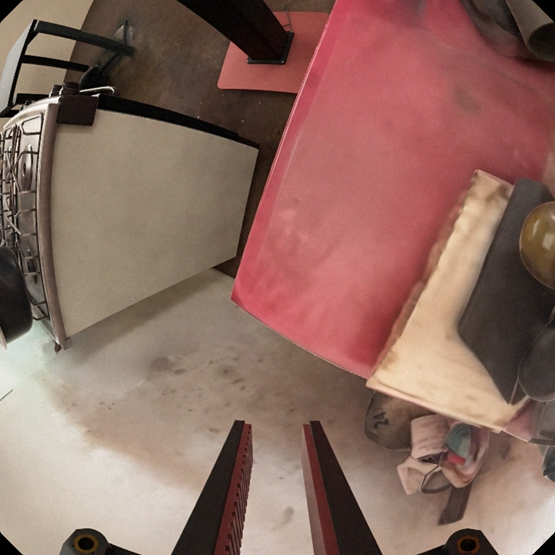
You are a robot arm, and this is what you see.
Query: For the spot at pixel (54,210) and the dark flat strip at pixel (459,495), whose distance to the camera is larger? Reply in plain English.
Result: The dark flat strip at pixel (459,495) is further.
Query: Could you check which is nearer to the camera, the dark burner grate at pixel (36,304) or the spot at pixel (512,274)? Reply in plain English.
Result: It's the spot at pixel (512,274).
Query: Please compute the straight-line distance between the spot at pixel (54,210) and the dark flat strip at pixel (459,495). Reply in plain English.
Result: ~1.255 meters
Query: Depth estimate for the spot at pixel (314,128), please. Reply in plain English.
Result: Maybe 0.221 meters.
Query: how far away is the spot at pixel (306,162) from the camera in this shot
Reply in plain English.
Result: I'd estimate 0.234 meters.
